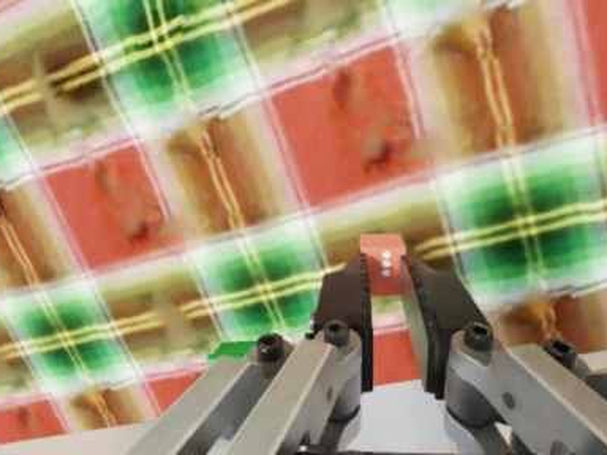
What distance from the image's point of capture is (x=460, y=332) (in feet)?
0.211

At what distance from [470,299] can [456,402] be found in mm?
25

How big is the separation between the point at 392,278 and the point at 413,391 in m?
0.477

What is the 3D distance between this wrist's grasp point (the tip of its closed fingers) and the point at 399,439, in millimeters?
533

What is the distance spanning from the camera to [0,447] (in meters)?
1.127

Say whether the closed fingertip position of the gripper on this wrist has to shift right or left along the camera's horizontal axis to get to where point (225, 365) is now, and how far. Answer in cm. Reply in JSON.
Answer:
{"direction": "left", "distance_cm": 4.4}

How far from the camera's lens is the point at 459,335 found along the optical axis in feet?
0.208

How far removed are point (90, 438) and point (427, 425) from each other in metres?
1.032

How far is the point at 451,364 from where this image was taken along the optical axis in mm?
62

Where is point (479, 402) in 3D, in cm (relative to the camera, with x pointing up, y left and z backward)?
(-3.4, -3.5, -6.0)

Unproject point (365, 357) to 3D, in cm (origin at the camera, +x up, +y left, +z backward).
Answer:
(-3.0, -1.5, -7.3)

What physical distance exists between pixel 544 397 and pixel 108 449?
1.333 metres

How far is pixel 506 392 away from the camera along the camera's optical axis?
4.9 centimetres

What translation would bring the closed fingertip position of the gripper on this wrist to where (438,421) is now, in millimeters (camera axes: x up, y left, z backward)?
(-311, -196, -390)

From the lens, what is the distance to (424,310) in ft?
0.257

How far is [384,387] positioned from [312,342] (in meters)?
0.529

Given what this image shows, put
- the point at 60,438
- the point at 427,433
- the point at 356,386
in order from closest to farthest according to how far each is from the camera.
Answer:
the point at 356,386
the point at 427,433
the point at 60,438

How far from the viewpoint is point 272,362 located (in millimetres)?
61

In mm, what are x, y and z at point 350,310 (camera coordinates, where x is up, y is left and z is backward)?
(-20, -12, -78)

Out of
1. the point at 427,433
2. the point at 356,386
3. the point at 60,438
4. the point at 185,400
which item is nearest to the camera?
the point at 185,400

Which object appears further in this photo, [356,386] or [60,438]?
[60,438]

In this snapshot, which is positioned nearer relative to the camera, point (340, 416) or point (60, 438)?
point (340, 416)

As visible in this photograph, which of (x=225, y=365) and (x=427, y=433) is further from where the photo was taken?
(x=427, y=433)

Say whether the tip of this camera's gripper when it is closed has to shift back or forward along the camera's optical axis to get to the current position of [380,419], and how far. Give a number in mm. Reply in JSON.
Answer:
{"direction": "forward", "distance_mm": 388}

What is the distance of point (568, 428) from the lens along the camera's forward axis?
3.8 centimetres

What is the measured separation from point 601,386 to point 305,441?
4.4 cm

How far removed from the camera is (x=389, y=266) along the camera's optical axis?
117mm
